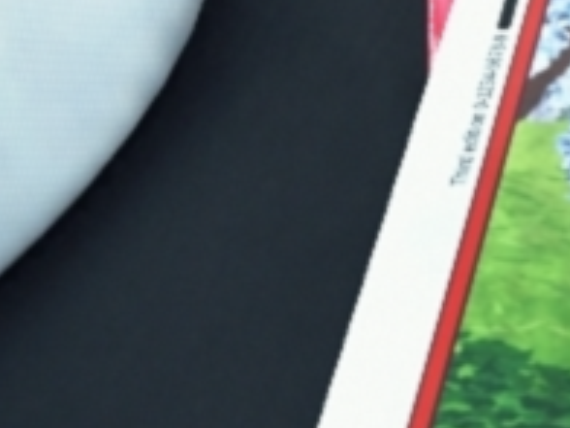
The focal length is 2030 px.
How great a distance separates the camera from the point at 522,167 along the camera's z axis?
0.948ft

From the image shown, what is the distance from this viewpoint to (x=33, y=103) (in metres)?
0.339

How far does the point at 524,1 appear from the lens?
31.4cm

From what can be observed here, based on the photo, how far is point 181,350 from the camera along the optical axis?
333 mm

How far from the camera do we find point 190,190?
359 millimetres

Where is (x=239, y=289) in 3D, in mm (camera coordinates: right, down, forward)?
(-8, 13, 340)

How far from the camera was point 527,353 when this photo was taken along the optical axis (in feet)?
0.869

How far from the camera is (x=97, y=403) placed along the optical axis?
32.9cm

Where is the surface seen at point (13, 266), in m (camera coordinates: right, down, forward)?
(-0.047, 0.009, 0.355)

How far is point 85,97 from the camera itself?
0.350 metres

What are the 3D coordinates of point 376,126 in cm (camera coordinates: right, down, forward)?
(1.6, -1.6, 36.0)

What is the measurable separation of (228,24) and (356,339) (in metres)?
0.128

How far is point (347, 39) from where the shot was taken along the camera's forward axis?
1.241 ft
